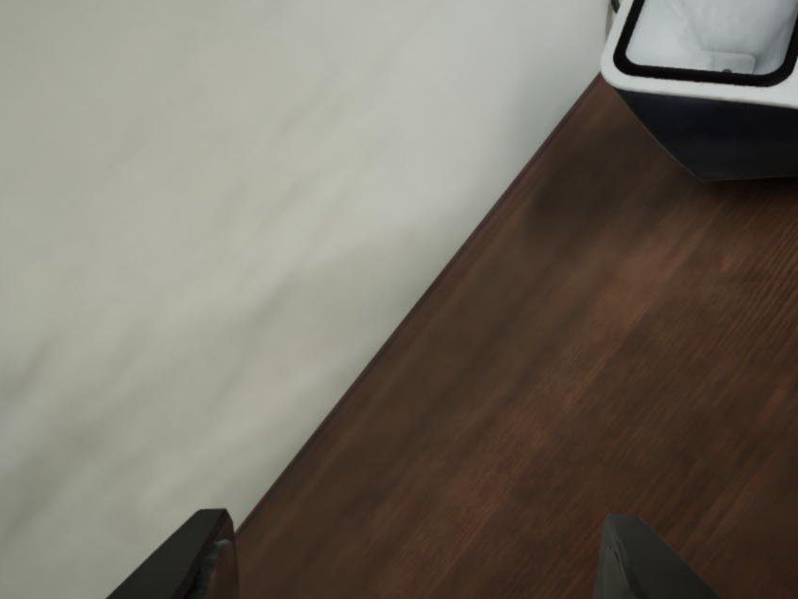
Would you need to slide right to line up with the barcode scanner?
Answer:
yes
For the spot at pixel (734,533), what's the left/right correction for the gripper?
Answer:
right: 13.0 cm
how far in front of the tool tip is the barcode scanner, along the approach
Answer:
roughly 35.6 cm
